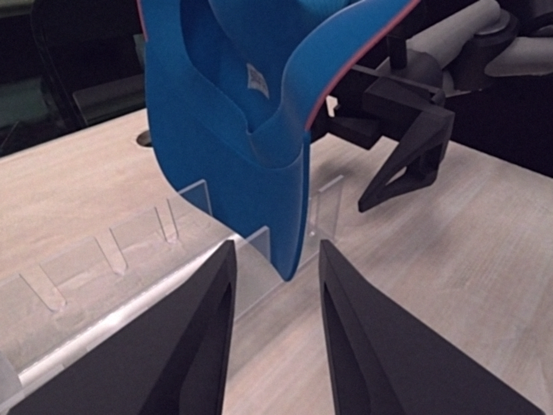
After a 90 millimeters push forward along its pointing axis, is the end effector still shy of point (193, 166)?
yes
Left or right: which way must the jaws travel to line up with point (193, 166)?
left
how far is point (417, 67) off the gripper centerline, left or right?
116 millimeters to the right
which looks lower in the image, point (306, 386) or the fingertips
point (306, 386)
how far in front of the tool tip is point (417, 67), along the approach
205 millimeters
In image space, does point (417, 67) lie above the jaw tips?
yes
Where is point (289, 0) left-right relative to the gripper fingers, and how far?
4 millimeters to the right
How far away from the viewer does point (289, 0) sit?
131 millimeters
